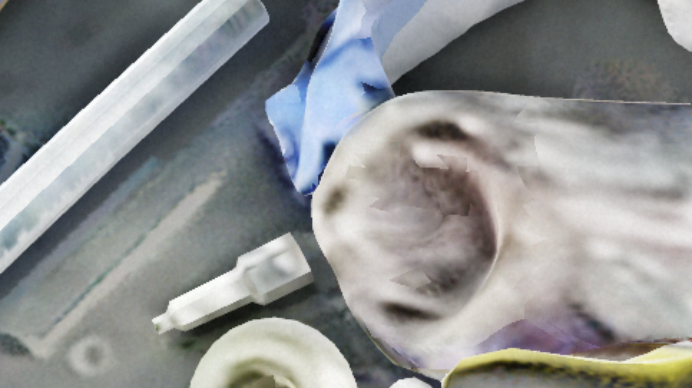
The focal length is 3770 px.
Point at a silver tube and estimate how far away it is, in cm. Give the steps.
Position in the image: (119, 109)
Edges: (72, 118), (114, 164)
Apparent size = sqrt((114 - 72)^2 + (164 - 118)^2) = 62 px
Physical size: about 1.8 cm
Distance = focal length * physical size / apparent size = 3770 * 1.8 / 62 = 109.5 cm
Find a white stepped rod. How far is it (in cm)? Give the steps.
Position in the image: (255, 282)
Edges: (156, 329), (303, 255)
Apparent size = sqrt((303 - 156)^2 + (329 - 255)^2) = 165 px
Physical size: about 4.7 cm
Distance = focal length * physical size / apparent size = 3770 * 4.7 / 165 = 107.4 cm
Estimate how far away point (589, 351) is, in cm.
105.7
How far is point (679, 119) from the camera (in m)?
1.08
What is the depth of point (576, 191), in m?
1.05
